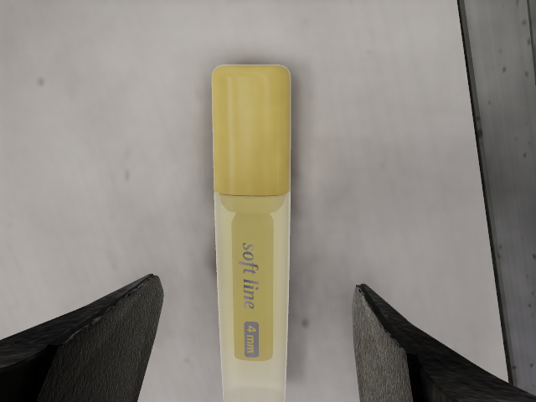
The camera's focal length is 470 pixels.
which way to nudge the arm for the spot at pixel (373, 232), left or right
right
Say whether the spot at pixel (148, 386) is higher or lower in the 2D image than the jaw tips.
lower
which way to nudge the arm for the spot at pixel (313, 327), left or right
right
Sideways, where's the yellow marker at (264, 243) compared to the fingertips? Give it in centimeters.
right 0.2 cm
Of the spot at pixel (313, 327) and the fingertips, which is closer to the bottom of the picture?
the spot at pixel (313, 327)
